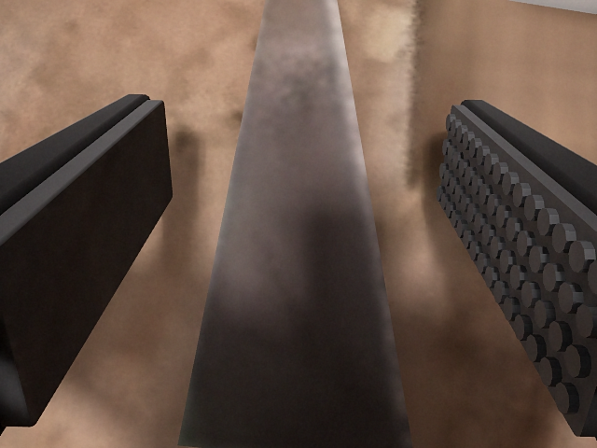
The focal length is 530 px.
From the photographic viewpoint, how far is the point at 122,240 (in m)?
0.080

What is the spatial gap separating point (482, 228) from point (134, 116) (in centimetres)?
5.9

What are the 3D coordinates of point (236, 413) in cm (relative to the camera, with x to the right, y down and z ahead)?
(-1.2, 3.5, 9.9)

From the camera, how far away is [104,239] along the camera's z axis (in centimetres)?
7.2

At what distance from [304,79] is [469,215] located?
0.051m

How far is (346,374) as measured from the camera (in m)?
0.101

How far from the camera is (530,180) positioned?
0.217 ft

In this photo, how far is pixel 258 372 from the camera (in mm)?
101

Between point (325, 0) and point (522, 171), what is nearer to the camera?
point (522, 171)

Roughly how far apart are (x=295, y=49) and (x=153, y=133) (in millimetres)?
42

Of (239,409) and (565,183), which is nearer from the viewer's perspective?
(565,183)

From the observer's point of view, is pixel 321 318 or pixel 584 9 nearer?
pixel 321 318

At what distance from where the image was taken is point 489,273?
77 mm

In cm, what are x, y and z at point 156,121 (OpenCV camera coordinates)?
(-2.6, -1.8, 9.6)

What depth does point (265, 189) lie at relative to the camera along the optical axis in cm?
11.1

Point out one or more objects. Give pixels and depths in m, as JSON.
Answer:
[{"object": "dark wedge", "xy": [305, 356], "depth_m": 0.102}]

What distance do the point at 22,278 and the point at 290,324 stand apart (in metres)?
0.060

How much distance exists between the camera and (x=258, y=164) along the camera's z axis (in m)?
0.112
